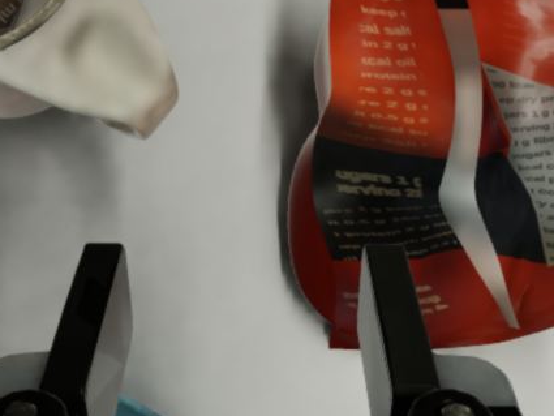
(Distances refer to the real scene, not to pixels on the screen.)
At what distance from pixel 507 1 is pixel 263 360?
0.496 feet

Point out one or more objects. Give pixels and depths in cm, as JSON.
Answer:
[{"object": "red snack bag", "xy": [442, 58], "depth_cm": 26.1}]

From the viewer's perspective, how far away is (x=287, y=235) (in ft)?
1.060

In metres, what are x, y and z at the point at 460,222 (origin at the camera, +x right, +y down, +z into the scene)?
(0.060, 0.005, 0.280)

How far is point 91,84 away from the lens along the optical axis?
23.5 cm

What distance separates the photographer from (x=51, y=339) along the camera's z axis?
309 mm

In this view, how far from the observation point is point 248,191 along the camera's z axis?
12.74 inches

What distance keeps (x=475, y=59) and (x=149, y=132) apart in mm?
100

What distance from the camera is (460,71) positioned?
0.848 ft

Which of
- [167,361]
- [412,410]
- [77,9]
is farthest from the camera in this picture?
[167,361]

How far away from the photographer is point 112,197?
1.044 ft

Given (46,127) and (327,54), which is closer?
(327,54)

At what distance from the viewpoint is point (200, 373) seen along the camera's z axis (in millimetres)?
313

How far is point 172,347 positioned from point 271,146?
0.084m

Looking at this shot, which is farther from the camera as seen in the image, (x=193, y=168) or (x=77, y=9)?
(x=193, y=168)

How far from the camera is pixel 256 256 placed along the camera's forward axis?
321mm

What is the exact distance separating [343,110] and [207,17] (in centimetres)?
8.1

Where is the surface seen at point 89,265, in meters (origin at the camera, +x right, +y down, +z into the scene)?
(-0.033, 0.010, 0.149)
